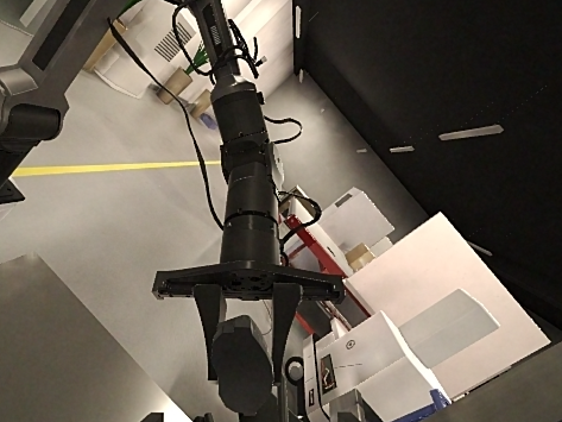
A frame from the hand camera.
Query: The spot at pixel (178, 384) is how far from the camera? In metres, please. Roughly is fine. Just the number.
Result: 1.4
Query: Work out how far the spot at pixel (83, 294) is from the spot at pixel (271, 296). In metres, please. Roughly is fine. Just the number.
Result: 1.4
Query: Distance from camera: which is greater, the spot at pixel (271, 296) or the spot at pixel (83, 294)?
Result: spot at pixel (83, 294)
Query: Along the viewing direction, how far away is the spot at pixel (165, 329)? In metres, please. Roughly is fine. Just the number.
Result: 1.5
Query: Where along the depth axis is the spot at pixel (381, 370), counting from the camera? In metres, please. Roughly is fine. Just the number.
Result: 1.6
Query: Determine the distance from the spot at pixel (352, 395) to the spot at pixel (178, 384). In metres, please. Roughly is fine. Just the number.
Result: 1.1
